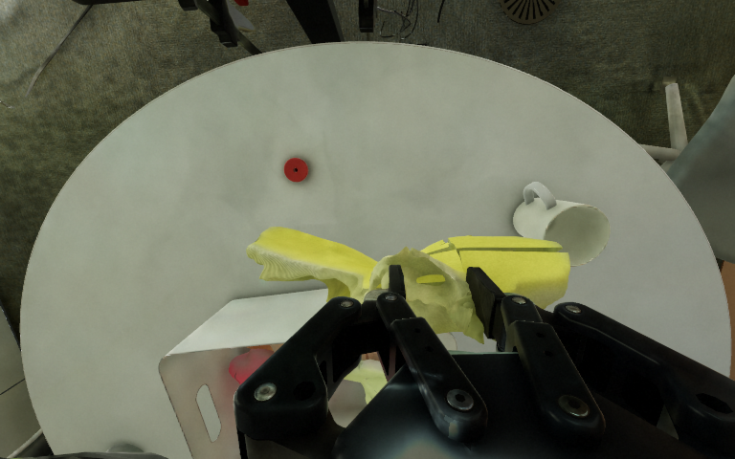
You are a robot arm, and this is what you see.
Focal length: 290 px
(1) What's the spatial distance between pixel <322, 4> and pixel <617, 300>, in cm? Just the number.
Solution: 77.9
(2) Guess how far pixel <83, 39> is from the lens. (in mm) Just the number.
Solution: 1076
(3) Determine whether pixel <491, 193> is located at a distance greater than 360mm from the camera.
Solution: yes
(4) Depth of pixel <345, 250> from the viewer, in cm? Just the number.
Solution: 28.0
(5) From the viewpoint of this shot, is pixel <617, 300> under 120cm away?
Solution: yes
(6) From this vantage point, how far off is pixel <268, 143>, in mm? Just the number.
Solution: 450
